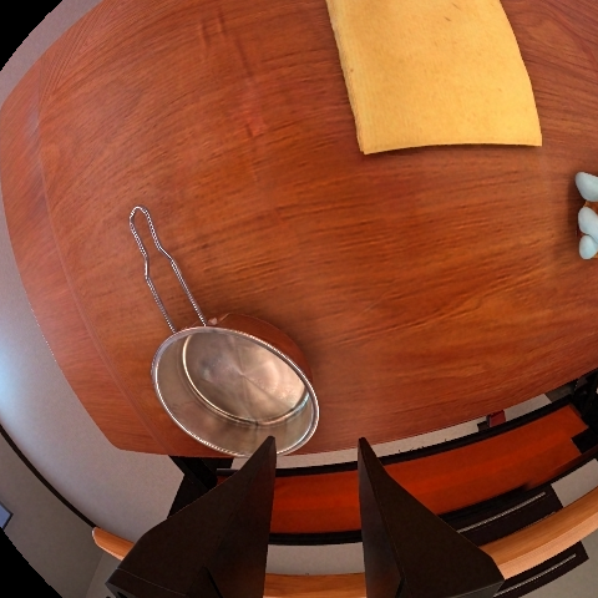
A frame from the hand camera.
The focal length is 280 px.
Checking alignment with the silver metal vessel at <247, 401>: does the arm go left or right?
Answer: Left
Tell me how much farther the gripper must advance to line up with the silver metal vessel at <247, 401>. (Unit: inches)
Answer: 2.6 in
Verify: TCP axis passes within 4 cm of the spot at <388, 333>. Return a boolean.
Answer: False
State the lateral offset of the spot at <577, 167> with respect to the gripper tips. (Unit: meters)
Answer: 0.163 m to the right
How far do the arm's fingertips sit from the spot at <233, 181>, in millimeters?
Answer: 130 mm
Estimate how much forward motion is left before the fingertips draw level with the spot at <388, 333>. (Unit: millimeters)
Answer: 48 mm
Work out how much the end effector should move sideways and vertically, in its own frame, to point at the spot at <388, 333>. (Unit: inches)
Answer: 1.5 in to the right, 1.7 in up
